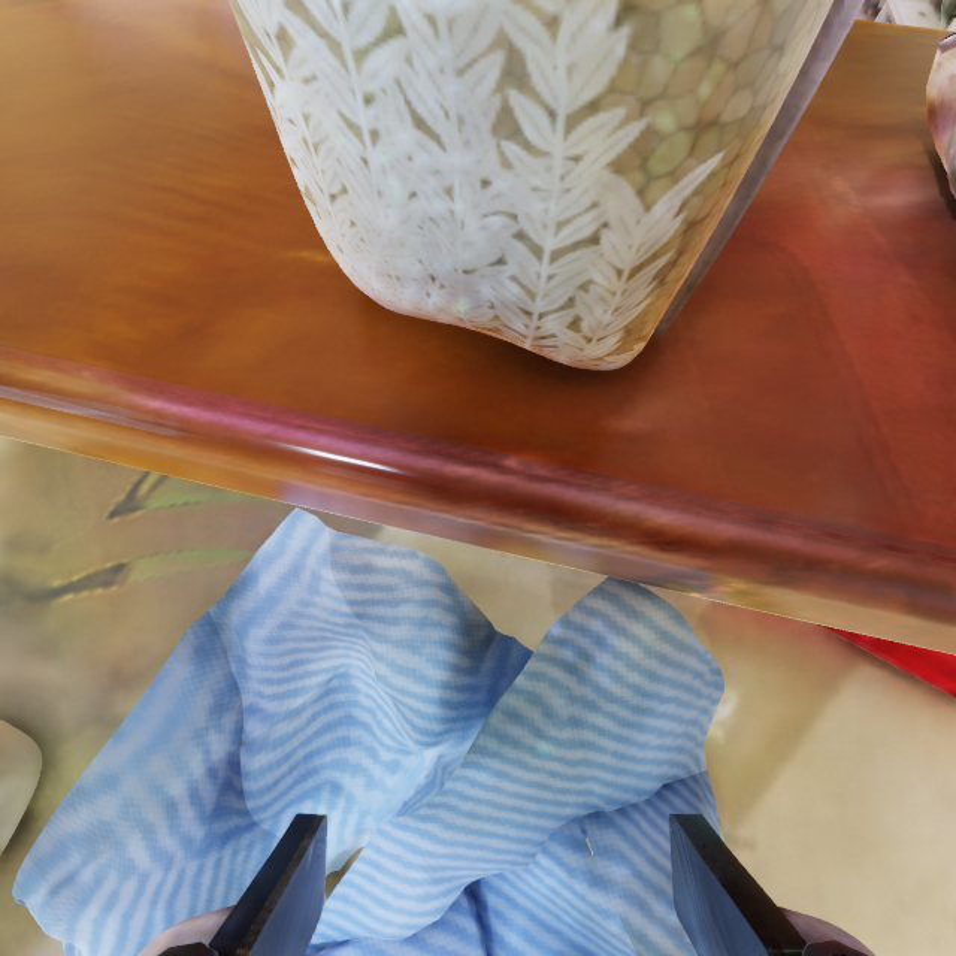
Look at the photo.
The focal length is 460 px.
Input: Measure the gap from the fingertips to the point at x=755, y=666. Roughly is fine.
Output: I'd put it at 7 inches.
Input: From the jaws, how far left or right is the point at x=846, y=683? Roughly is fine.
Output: It's 7 inches right.
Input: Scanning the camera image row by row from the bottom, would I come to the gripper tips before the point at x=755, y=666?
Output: Yes.
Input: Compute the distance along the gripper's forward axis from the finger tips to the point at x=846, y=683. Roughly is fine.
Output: Approx. 5 inches.
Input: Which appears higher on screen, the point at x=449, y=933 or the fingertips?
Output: In the camera image, the fingertips appear higher than the point at x=449, y=933.
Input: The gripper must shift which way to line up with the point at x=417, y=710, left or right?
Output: Should be left.
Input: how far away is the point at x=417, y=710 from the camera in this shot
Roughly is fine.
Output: Roughly 6 inches.
